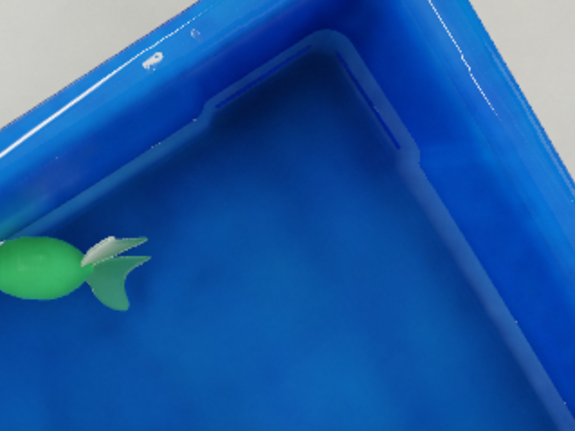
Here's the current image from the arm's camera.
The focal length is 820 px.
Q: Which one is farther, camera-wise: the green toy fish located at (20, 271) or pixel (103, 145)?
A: green toy fish located at (20, 271)
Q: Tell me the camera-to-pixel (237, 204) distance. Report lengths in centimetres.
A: 22.4
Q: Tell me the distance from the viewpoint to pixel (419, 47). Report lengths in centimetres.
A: 15.2
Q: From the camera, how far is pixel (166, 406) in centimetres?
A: 22.5
